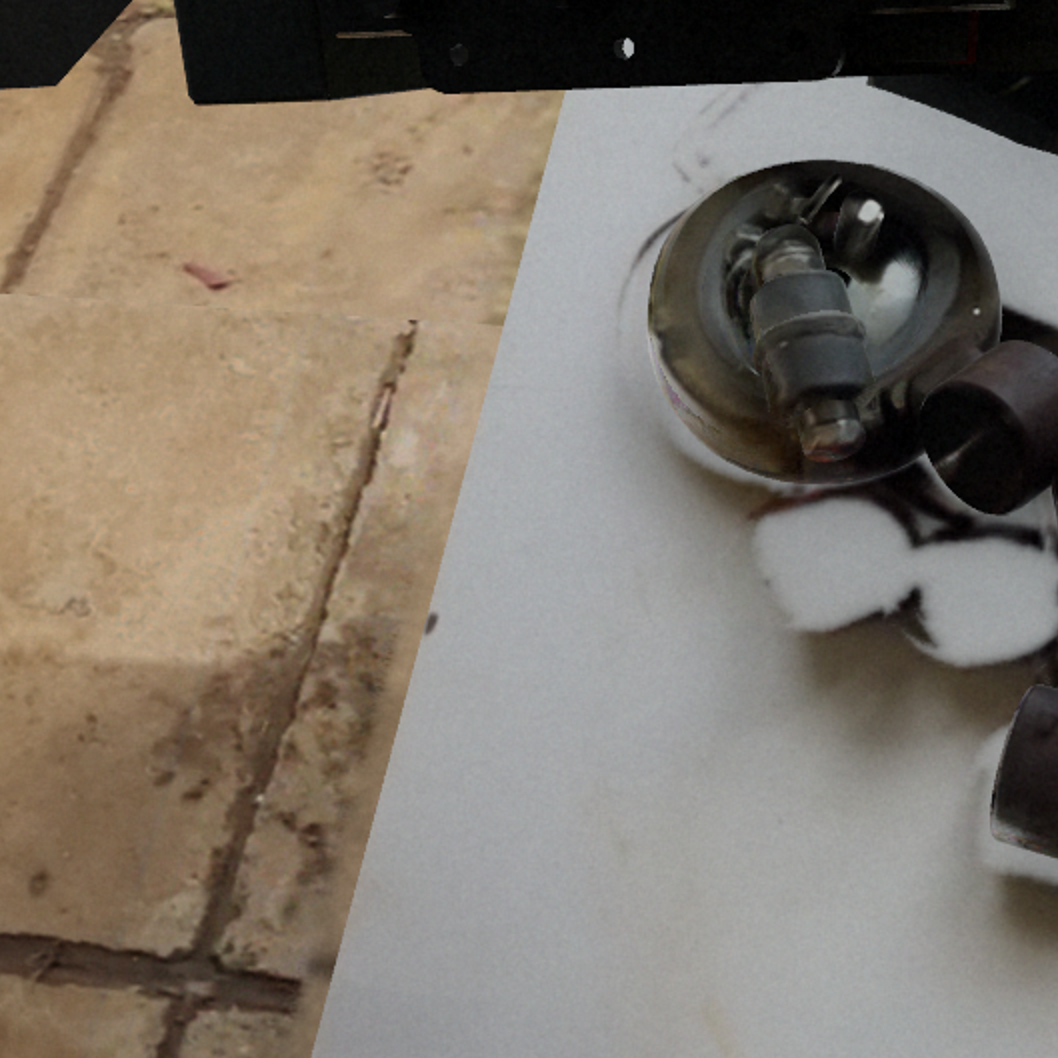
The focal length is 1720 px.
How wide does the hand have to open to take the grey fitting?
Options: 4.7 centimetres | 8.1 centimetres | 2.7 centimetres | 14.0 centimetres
2.7 centimetres

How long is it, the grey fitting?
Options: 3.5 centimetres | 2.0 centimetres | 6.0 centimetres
6.0 centimetres

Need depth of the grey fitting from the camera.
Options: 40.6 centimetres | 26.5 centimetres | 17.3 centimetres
40.6 centimetres

